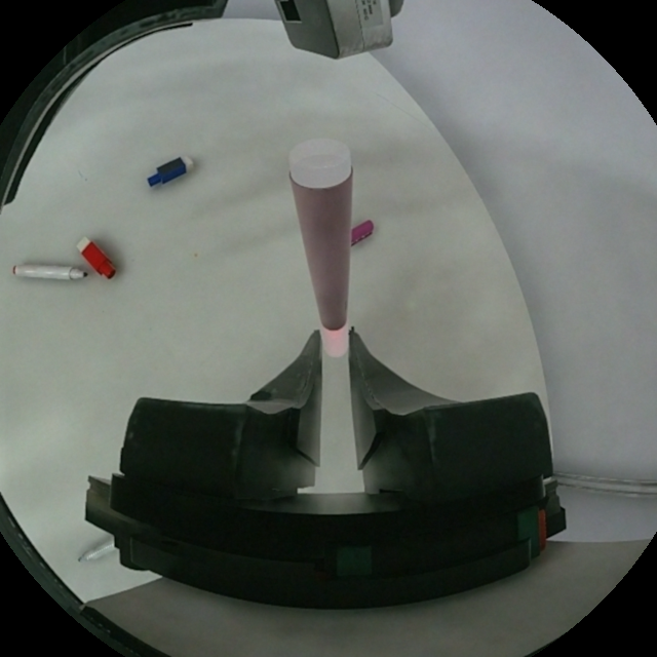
Quick check: how far is the spot at column 437, row 233 from the blue pen cap at column 177, row 170?
1. 184.3 cm
2. 98.3 cm
3. 52.4 cm
4. 28.0 cm
4

Quick check: how far is the pink pen at column 320, row 236 from the spot at column 187, row 248?
1. 25.6 cm
2. 16.3 cm
2

Quick check: how far is the spot at column 107, row 442 from the white pen at column 49, row 274?
1. 6.6 cm
2. 9.4 cm
3. 13.3 cm
4. 18.8 cm
3

Quick check: how far is the red pen cap at column 106, row 268 from the spot at column 200, row 247?
1. 15.0 cm
2. 10.6 cm
3. 7.4 cm
3

Quick check: how far is the spot at column 233, row 213 from the spot at column 322, row 555?
1. 22.1 cm
2. 6.5 cm
3. 3.6 cm
4. 12.0 cm
1

Estimate the camera's range to the spot at column 233, row 213.
1. 19.2 cm
2. 31.7 cm
3. 11.6 cm
1

Where along the depth axis is the red pen cap at column 106, row 268, counting from the camera?
1. 8.3 cm
2. 5.0 cm
3. 13.7 cm
3

